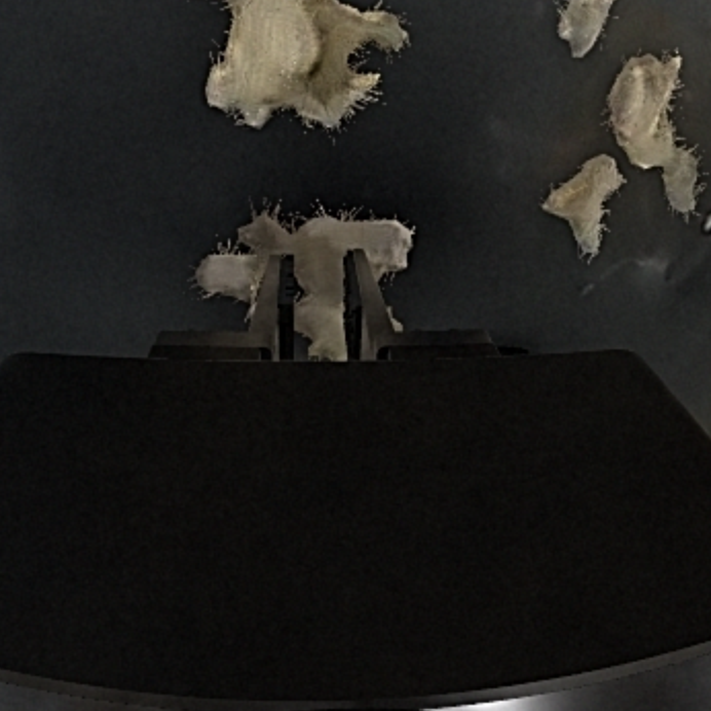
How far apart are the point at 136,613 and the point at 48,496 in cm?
2.6

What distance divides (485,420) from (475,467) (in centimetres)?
1.3

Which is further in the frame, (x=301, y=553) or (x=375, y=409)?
(x=375, y=409)

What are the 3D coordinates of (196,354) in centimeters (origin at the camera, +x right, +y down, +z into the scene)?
(-3.2, 0.0, 13.1)

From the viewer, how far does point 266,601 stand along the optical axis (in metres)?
0.077

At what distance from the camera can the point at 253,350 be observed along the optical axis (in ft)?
0.438

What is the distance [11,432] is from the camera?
0.100 metres

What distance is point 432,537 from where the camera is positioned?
8.8 cm

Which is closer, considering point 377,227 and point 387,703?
point 387,703

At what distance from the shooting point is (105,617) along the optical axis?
0.072m

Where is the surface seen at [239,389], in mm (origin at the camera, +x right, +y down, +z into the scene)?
(-21, 6, 117)

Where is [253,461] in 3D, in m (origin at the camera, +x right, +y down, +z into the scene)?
(-0.015, 0.017, 0.100)

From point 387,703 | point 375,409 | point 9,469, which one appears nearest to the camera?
point 387,703

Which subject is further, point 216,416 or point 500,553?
point 216,416

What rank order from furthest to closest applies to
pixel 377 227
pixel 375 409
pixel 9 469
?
1. pixel 377 227
2. pixel 375 409
3. pixel 9 469

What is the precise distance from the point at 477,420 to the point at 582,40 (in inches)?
5.33

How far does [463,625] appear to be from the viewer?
75mm

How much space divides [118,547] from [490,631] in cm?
4.9

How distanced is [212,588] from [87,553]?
1.8 cm

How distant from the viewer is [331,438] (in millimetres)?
106

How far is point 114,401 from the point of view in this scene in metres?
0.111

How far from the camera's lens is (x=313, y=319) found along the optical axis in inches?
8.09

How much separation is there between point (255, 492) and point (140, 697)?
3.7 centimetres
